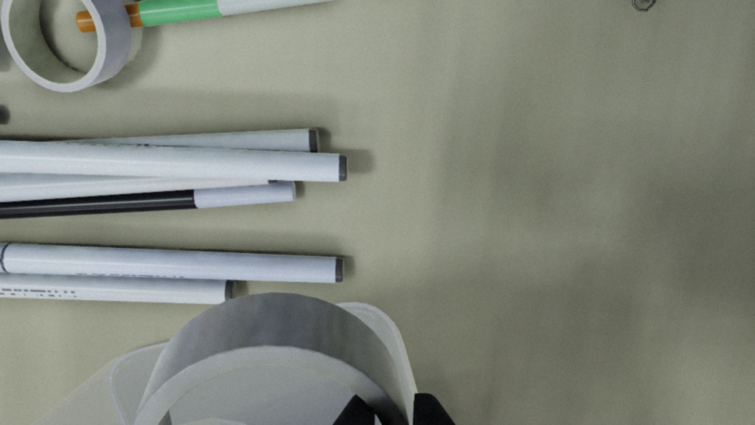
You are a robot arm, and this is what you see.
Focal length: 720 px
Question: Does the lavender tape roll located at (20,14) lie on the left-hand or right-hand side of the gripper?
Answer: left

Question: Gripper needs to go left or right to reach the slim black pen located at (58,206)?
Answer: left

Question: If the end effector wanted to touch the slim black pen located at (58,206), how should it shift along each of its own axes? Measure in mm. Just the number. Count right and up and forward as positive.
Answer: [-137, -39, 174]

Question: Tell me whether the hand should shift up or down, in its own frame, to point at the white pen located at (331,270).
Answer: down

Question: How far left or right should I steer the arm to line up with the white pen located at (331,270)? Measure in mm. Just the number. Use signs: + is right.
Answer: -26

